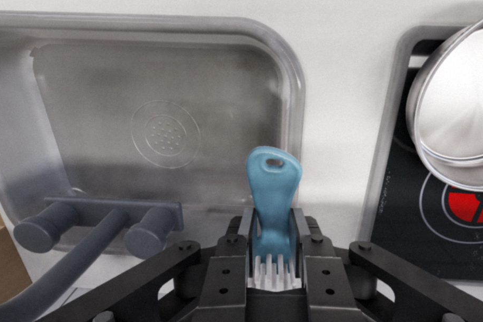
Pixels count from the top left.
### How far to the side of the end effector does the silver pot at [462, 104] lie? (Unit: cm)
11.7 to the right

### From the camera, how far is the silver pot at [462, 104]? (Unit: cm) Number only.
16.7

### Need the vertical delta between the gripper's pointing axis and the silver pot at [462, 104] in tool coordinates. (Unit: cm)
6.8 up

